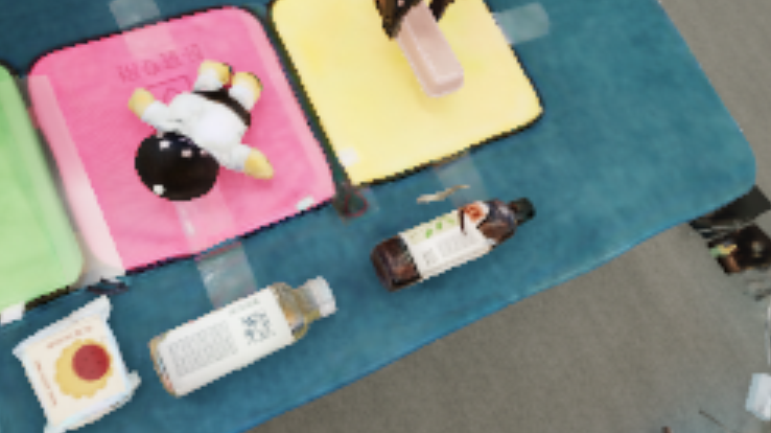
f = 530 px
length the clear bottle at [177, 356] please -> It's 16.5 centimeters long.
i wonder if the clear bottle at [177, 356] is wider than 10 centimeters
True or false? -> False
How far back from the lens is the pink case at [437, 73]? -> I'd say 60.6 centimeters.
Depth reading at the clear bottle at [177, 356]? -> Somewhere near 49.7 centimeters.
